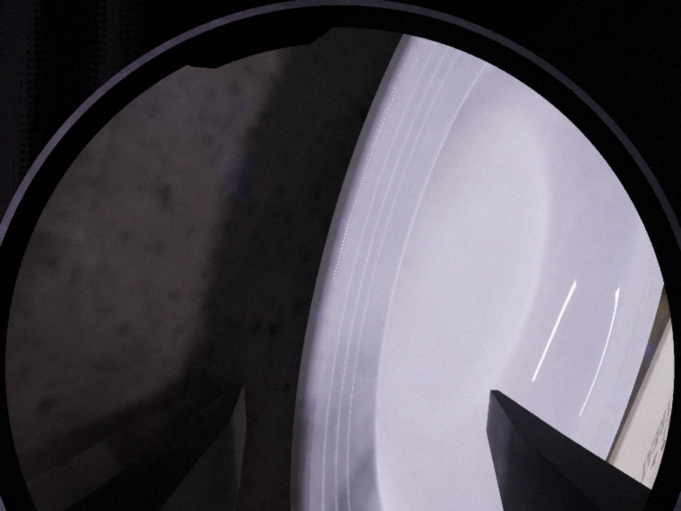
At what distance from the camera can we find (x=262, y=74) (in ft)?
0.363

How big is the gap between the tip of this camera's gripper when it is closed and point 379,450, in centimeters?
5.3

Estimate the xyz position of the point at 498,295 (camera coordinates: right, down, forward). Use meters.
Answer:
(0.054, 0.014, 0.198)

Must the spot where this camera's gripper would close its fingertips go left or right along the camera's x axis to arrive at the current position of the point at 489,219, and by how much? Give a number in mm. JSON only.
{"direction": "right", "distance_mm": 41}

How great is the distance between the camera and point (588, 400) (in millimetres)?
234

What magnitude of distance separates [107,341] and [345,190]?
49mm

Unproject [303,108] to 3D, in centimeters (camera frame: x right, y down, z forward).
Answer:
(-0.8, -3.0, 12.1)

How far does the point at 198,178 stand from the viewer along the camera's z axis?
105 mm

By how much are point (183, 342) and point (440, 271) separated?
81 mm

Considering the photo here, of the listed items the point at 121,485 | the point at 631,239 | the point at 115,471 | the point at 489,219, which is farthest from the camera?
the point at 631,239

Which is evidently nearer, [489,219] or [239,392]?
[239,392]

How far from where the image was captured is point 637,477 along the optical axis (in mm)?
515

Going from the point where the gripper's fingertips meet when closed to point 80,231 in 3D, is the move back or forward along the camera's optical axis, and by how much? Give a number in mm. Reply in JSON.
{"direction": "back", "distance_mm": 22}

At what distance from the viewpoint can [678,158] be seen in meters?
0.016

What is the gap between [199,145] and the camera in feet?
0.340

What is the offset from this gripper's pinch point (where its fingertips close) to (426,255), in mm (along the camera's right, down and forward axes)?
(19, -31, 46)

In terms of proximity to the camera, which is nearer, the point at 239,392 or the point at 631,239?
the point at 239,392

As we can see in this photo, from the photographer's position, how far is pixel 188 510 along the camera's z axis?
80 mm

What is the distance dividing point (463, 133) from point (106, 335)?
0.109 m

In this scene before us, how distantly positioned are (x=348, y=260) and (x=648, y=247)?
0.199m

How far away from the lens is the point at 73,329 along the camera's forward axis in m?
0.094

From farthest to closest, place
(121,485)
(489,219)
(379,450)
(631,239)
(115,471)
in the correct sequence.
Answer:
(631,239)
(489,219)
(379,450)
(115,471)
(121,485)

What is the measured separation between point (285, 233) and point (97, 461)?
5.6 centimetres

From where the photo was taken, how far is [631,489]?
77mm

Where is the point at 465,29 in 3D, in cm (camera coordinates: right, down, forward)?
(0.4, -0.6, 1.7)

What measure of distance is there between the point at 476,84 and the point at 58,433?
0.129 m

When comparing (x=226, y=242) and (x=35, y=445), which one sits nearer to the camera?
(x=35, y=445)
